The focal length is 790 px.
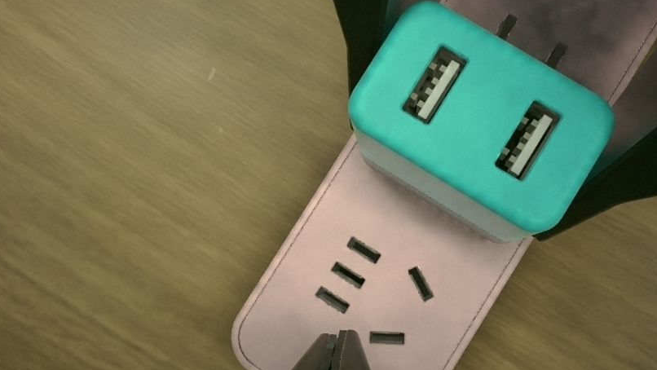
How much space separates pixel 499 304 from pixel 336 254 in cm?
4.8

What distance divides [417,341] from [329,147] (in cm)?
5.7

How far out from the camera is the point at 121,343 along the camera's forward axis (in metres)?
0.200

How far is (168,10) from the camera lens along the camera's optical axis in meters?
0.208

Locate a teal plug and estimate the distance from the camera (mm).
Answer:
(498, 134), 126 mm

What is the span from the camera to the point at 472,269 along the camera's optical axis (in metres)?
0.168

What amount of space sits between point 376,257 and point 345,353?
0.212 feet

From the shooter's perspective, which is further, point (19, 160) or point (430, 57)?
point (19, 160)

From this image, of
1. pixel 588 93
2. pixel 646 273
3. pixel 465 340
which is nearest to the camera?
pixel 588 93

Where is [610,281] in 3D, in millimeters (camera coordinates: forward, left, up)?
(190, -69, -24)

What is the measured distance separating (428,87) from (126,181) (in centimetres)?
10.2

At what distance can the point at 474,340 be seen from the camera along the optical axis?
0.192m

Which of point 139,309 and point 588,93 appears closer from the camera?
point 588,93

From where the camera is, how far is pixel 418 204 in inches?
6.72

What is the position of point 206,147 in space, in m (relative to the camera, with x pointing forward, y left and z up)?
(0.203, 0.031, 0.010)

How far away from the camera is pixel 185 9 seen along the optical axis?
0.208 meters

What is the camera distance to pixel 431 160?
0.126 m

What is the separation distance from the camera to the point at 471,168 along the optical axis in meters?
0.126
